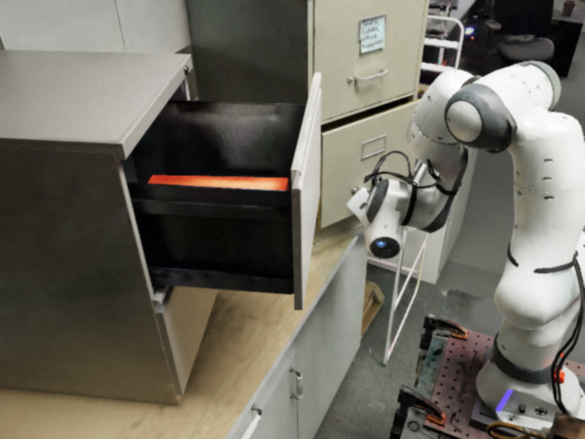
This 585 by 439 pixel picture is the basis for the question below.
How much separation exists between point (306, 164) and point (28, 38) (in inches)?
31.57

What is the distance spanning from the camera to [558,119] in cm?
82.1

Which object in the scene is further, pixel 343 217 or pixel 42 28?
pixel 343 217

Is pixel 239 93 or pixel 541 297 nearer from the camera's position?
pixel 541 297

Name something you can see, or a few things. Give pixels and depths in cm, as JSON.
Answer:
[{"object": "paper note", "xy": [370, 26], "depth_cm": 129.6}]

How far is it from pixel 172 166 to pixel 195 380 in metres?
0.509

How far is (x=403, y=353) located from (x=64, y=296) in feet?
5.700

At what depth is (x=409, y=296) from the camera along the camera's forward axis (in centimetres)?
269.5

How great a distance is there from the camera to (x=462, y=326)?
4.475 feet

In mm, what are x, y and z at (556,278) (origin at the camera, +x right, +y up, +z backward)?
(434, -97, -874)

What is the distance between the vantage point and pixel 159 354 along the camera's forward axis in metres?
1.101

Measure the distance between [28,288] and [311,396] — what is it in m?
1.063

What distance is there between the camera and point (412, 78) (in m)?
1.473

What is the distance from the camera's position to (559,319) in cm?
99.1

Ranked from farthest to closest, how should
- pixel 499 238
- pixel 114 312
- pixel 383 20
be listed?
pixel 499 238 > pixel 383 20 > pixel 114 312

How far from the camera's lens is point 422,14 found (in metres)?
1.374

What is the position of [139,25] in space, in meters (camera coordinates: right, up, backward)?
(-0.451, 0.572, -1.564)

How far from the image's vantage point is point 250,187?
872 mm
